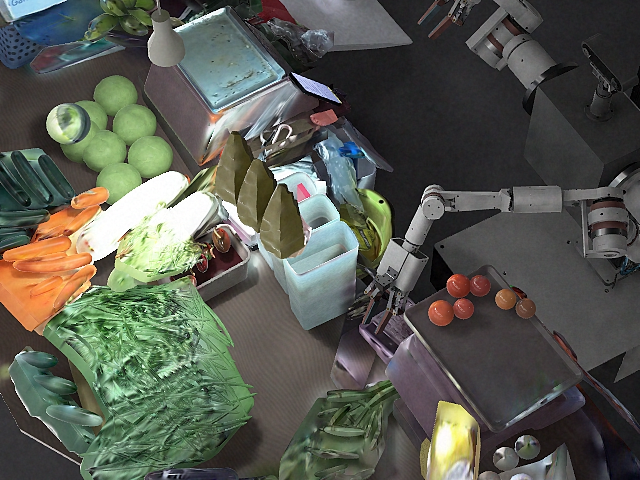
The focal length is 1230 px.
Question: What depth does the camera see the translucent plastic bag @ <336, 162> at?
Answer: Roughly 2.98 meters from the viewpoint.

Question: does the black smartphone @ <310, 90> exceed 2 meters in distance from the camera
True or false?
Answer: true

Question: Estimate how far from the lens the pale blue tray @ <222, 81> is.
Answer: Maybe 2.83 meters.

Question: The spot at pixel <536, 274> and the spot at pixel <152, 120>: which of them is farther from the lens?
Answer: The spot at pixel <536, 274>, I'd say.

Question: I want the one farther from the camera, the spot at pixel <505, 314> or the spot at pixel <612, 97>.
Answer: Farther: the spot at pixel <612, 97>

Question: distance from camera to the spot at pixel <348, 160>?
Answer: 3.00 meters, roughly.

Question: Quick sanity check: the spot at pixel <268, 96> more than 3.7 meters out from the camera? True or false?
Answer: false

